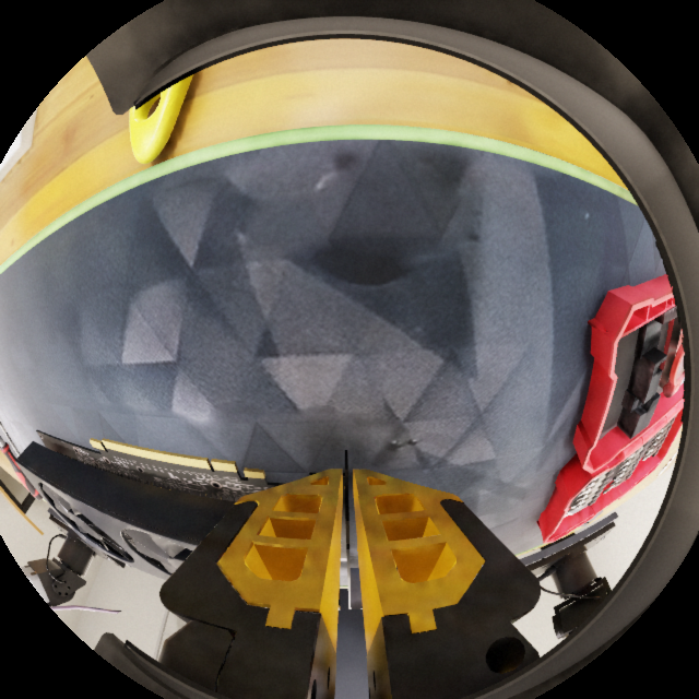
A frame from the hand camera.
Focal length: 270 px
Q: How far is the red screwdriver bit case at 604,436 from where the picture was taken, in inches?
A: The red screwdriver bit case at 604,436 has a depth from the camera of 3.9 in.
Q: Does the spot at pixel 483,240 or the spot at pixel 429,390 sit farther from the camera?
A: Between the spot at pixel 429,390 and the spot at pixel 483,240, the one that lies farther from the camera is the spot at pixel 429,390.
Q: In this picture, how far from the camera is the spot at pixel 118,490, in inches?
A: The depth of the spot at pixel 118,490 is 3.4 in.
